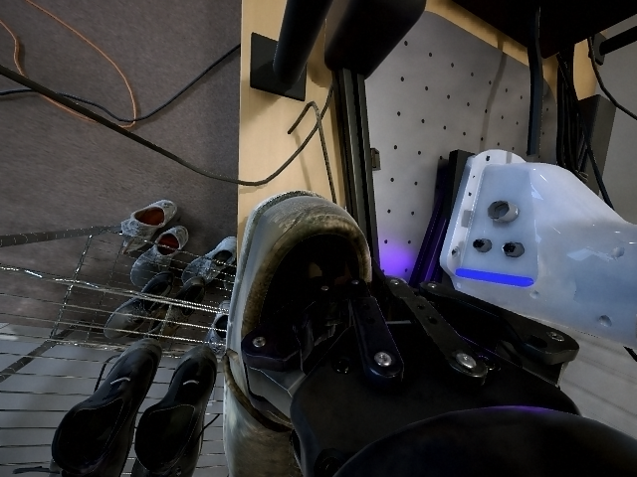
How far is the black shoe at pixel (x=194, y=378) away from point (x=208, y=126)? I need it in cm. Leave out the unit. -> 91.3
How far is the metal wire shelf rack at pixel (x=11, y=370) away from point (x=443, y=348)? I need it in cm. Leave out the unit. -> 100.5
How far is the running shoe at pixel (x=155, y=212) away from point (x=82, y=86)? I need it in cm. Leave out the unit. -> 47.3
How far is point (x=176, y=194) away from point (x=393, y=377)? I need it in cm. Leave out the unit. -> 102.9
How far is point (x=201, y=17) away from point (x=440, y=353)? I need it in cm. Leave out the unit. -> 128.5
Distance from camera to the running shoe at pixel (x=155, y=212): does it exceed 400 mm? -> Yes
